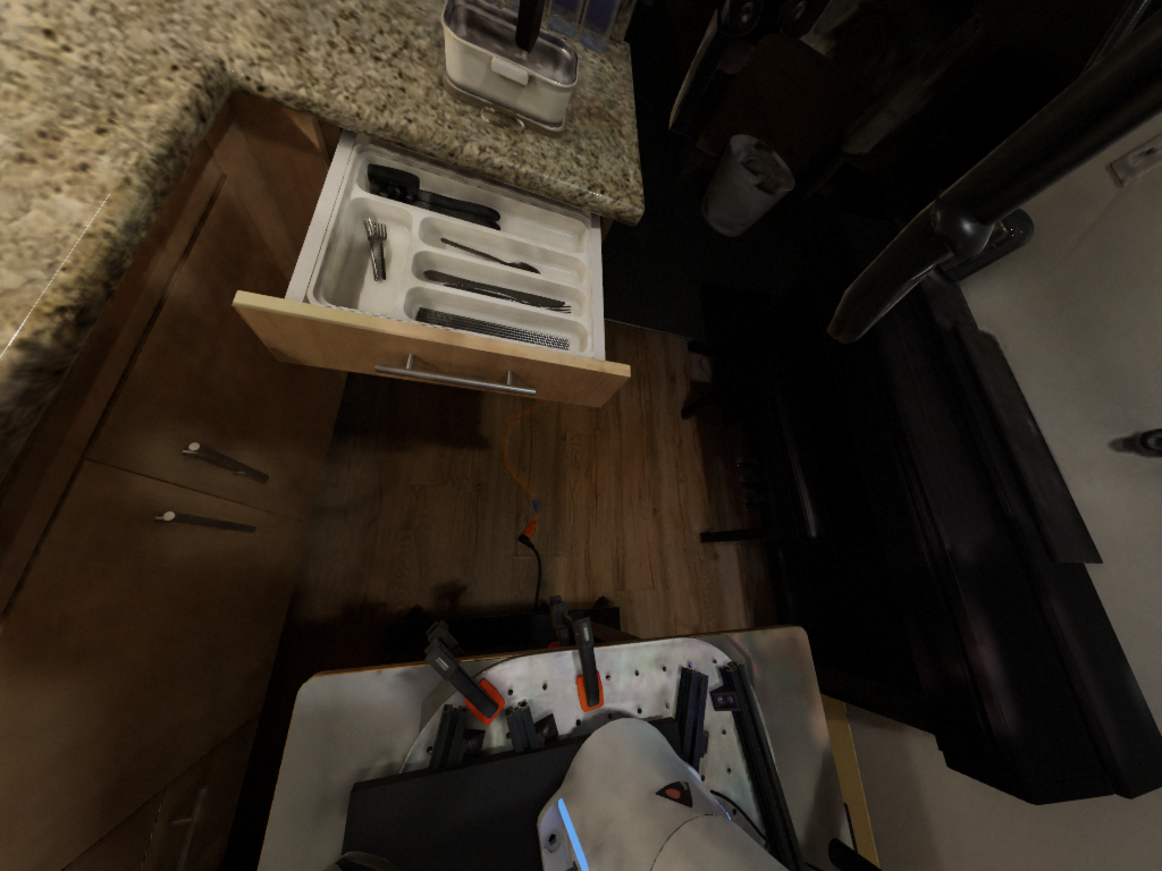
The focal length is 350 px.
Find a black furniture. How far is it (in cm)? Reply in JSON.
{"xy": [806, 446], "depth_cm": 106.2}
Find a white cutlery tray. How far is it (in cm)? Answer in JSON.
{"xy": [405, 285], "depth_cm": 47.8}
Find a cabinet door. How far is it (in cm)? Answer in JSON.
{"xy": [180, 666], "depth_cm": 50.9}
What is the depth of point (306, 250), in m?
0.440
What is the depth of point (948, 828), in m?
0.980
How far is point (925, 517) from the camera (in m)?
0.778
